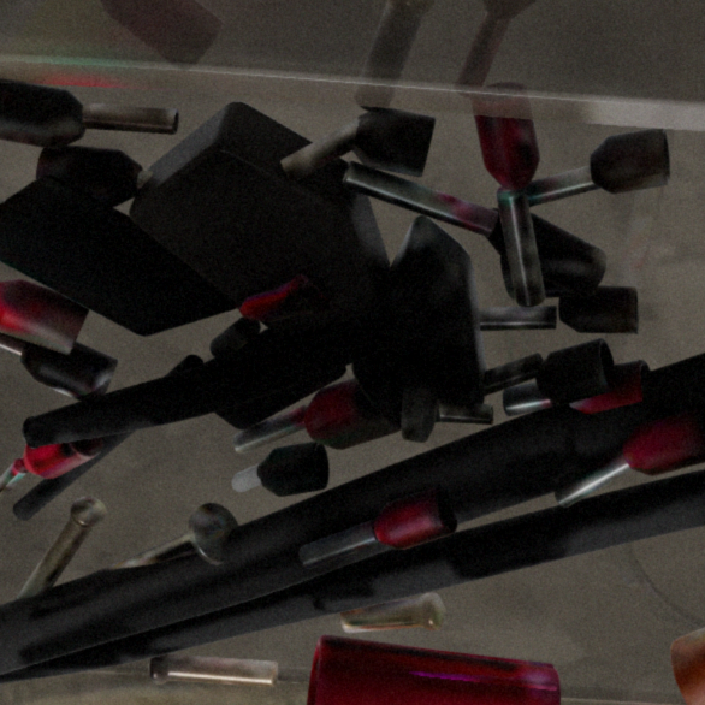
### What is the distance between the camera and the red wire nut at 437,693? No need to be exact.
15 centimeters.

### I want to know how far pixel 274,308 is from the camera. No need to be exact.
11 centimeters.

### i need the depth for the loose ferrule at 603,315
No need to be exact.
11 centimeters.

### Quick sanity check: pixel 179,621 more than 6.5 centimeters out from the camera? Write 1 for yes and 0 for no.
1

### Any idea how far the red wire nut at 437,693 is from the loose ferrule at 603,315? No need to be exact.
5 centimeters.

